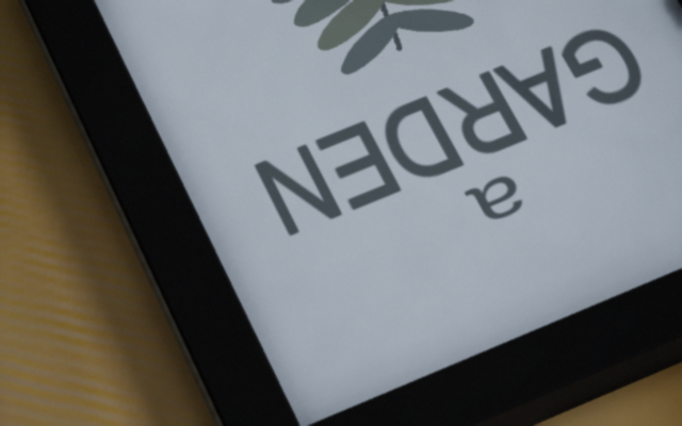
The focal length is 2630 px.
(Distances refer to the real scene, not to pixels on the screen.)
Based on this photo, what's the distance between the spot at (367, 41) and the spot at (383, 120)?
2.2 centimetres

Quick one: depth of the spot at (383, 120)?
59.6 centimetres

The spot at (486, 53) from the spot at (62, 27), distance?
9.8 centimetres

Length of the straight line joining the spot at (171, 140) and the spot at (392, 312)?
6.7 centimetres

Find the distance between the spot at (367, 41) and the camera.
60.7 centimetres

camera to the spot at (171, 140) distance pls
59.6 centimetres

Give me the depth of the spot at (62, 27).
60.8 centimetres

